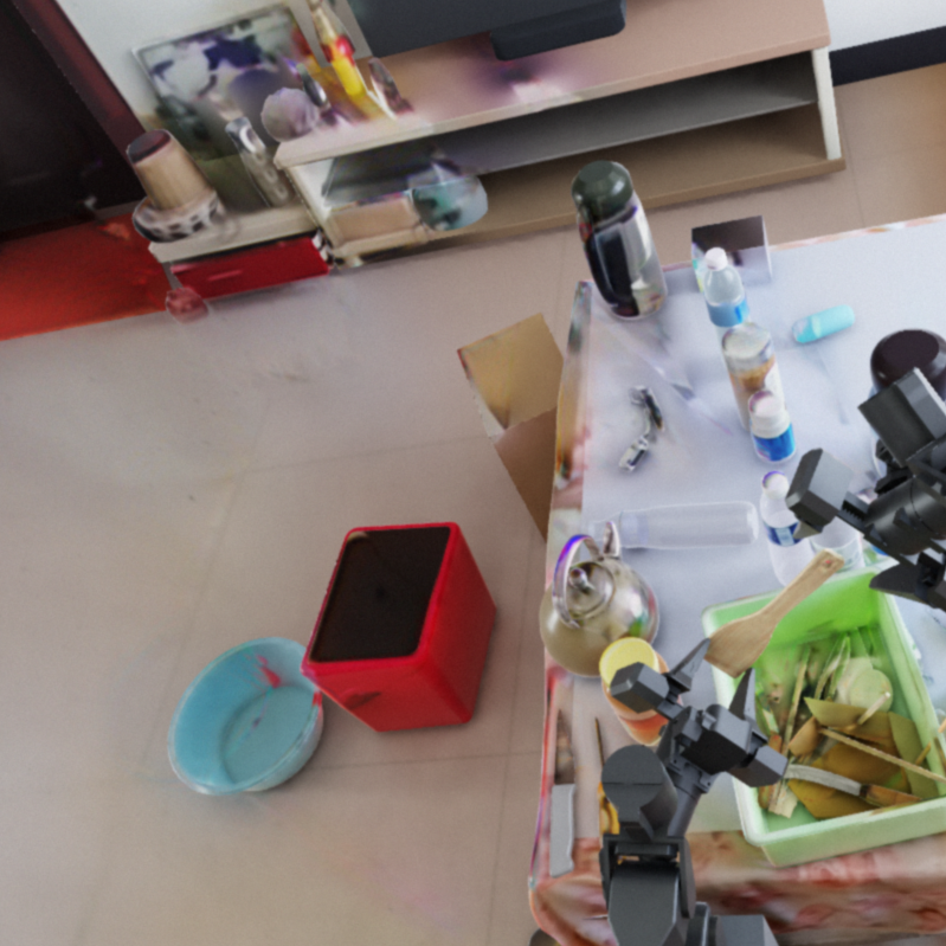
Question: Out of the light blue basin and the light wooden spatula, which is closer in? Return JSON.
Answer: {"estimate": "light wooden spatula"}

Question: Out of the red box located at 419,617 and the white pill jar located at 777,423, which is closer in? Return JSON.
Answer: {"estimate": "white pill jar"}

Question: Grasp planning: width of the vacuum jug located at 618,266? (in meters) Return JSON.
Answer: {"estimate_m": 0.12}

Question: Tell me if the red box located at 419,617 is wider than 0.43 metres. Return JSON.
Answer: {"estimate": false}

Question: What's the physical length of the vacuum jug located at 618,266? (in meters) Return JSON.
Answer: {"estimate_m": 0.30}

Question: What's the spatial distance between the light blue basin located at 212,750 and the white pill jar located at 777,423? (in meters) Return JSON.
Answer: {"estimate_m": 1.33}

